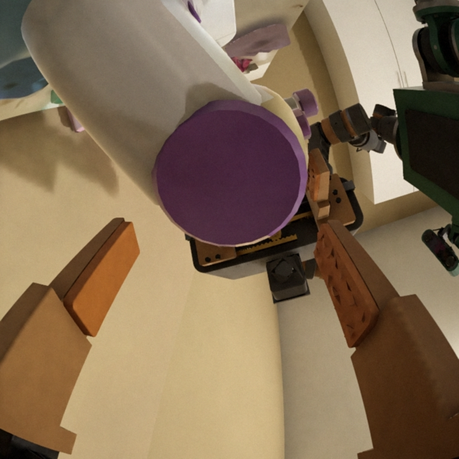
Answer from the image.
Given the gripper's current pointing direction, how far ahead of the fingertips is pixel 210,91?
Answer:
0.007 m
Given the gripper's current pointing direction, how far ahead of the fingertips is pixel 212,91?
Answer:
0.008 m
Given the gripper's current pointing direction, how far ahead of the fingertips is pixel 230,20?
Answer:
0.131 m
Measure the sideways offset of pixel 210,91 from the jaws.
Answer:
0.004 m to the left
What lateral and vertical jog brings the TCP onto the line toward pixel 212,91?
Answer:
0.003 m to the left, 0.042 m up
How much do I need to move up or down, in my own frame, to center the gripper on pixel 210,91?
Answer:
0.042 m up
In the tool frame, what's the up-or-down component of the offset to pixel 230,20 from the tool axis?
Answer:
0.115 m up
